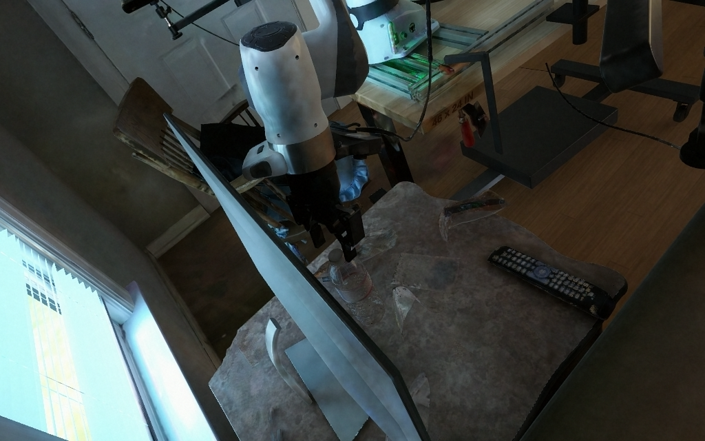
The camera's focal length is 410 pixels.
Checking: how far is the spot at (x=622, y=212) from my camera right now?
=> 139.6 centimeters
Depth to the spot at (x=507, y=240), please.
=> 82.1 centimeters
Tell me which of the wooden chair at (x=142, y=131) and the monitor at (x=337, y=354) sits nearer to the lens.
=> the monitor
